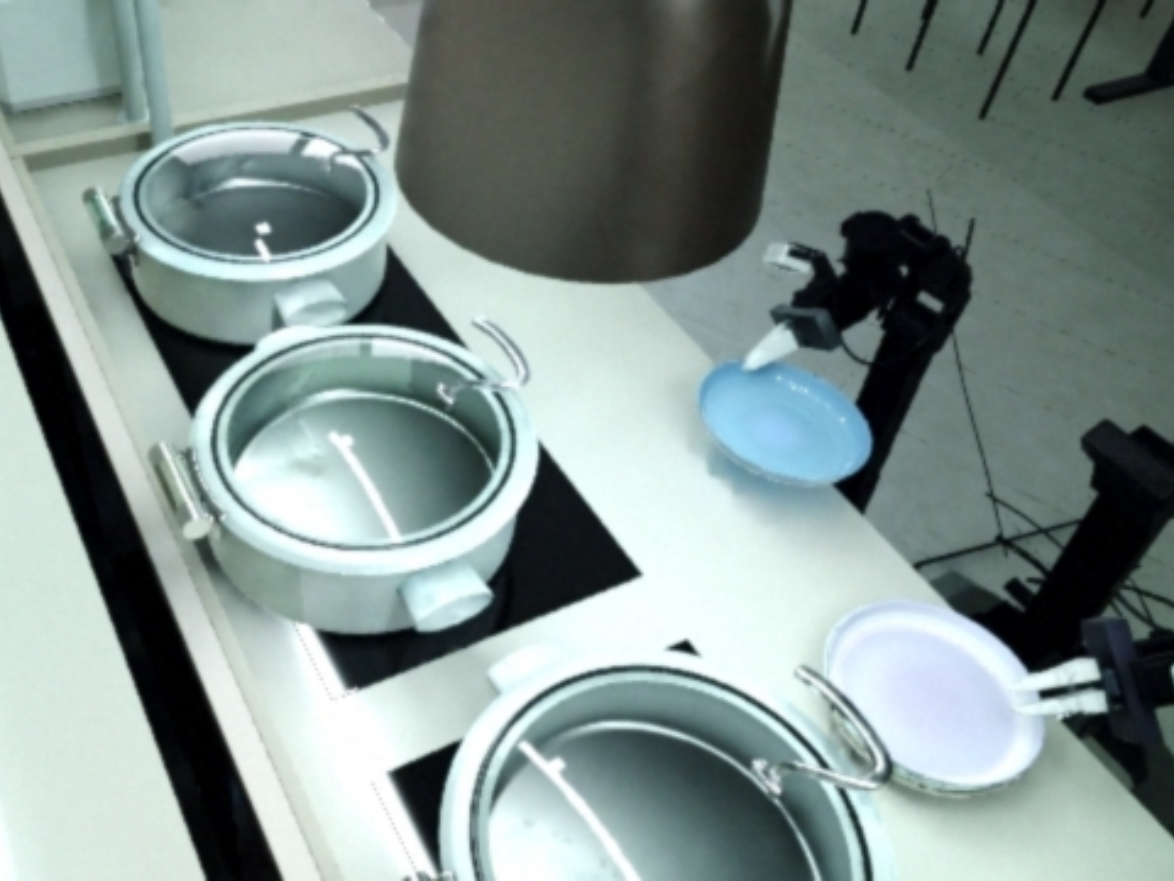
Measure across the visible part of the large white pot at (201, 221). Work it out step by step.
Real size ≈ 34.2 cm
Edge pixels: (106, 252), (395, 212)
Size in pixels = sqrt((395 - 106)^2 + (252 - 212)^2) = 292 px
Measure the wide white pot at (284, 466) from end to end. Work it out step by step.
Real size ≈ 34.8 cm
Edge pixels: (161, 489), (535, 469)
Size in pixels = sqrt((535 - 161)^2 + (489 - 469)^2) = 375 px
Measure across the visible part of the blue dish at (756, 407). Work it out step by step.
Real size ≈ 19.5 cm
Edge pixels: (698, 389), (868, 457)
Size in pixels = sqrt((868 - 698)^2 + (457 - 389)^2) = 183 px
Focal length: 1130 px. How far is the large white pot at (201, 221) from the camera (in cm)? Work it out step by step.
Depth = focal length * real size / size in pixels = 1130 * 34.2 / 292 = 132.3 cm
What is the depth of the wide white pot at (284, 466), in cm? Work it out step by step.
Depth = focal length * real size / size in pixels = 1130 * 34.8 / 375 = 104.9 cm
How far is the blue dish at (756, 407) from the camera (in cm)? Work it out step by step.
Depth = focal length * real size / size in pixels = 1130 * 19.5 / 183 = 120.4 cm
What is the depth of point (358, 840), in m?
0.943
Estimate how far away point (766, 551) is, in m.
1.193
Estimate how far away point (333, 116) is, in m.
1.753
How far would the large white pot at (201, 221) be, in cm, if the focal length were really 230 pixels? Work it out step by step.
Depth = focal length * real size / size in pixels = 230 * 34.2 / 292 = 26.9 cm
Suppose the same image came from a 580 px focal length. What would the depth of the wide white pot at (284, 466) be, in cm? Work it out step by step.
Depth = focal length * real size / size in pixels = 580 * 34.8 / 375 = 53.8 cm
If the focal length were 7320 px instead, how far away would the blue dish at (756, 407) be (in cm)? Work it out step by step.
Depth = focal length * real size / size in pixels = 7320 * 19.5 / 183 = 780.0 cm
